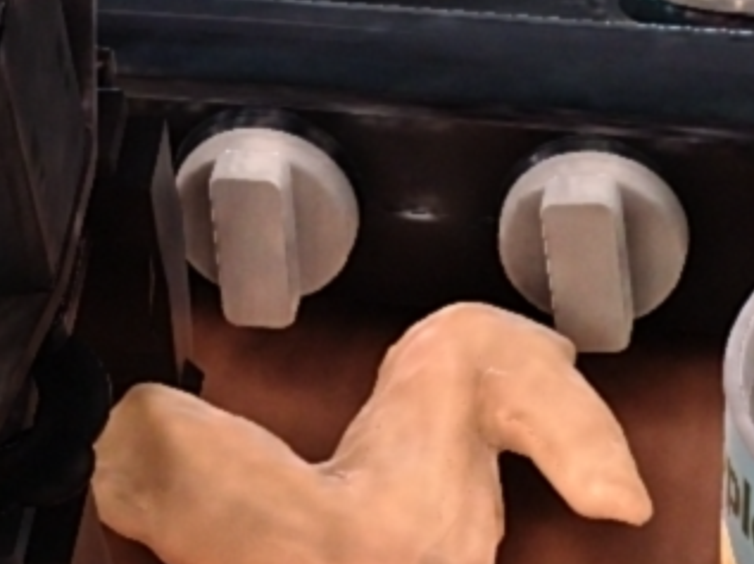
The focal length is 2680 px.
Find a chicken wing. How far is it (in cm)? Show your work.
Location: (179, 474)
Opposite edges: (140, 541), (615, 420)
Span in the image = √((615 − 140)² + (541 − 420)²) = 490 px
Physical span ≈ 6.5 cm
Distance = focal length × physical span / span in the image = 2680 × 6.5 / 490 = 35.6 cm
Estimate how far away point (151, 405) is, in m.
0.351
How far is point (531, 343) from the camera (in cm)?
36.6
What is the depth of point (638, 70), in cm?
37.2
